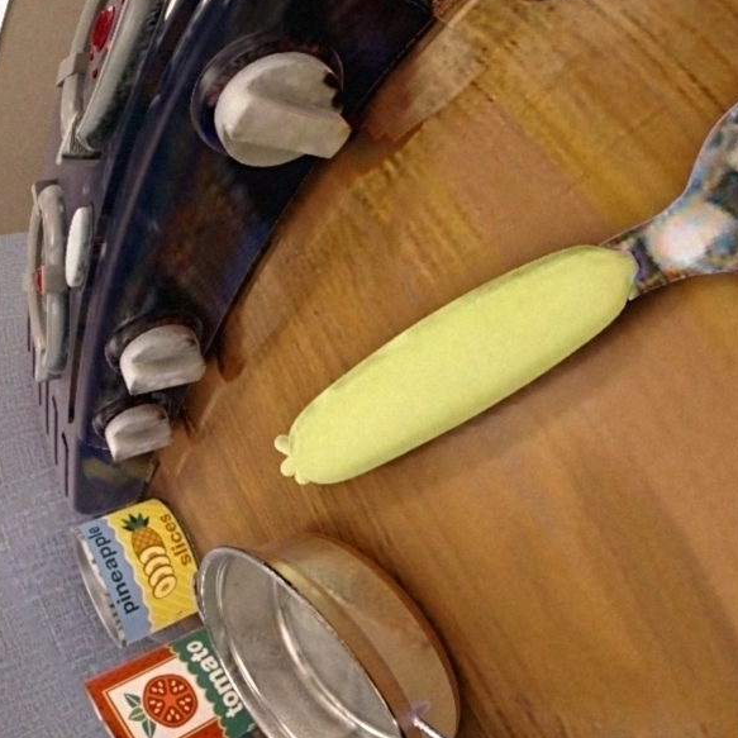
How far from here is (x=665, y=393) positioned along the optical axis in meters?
0.071

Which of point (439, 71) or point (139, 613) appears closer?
point (439, 71)

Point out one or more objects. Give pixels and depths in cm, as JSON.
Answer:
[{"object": "silver metal pot", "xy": [393, 717], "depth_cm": 8.5}]

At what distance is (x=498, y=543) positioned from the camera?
98 mm

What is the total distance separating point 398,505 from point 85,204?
0.132m

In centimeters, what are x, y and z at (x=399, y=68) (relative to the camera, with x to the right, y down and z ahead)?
(0.5, -7.3, 10.2)

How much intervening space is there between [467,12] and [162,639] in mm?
361

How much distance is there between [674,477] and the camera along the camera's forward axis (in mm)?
70

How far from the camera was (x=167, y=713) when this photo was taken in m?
0.171

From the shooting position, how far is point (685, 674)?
67 millimetres

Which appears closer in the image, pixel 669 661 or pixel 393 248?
pixel 669 661

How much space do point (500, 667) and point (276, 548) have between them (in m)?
0.069

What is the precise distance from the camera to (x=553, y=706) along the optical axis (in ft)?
0.297

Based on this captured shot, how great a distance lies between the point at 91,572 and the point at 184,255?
0.697ft

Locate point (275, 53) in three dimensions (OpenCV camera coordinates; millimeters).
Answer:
(-21, -64, 83)

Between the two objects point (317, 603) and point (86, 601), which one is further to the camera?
point (86, 601)

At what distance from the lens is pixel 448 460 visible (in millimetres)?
105

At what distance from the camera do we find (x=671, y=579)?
71 mm
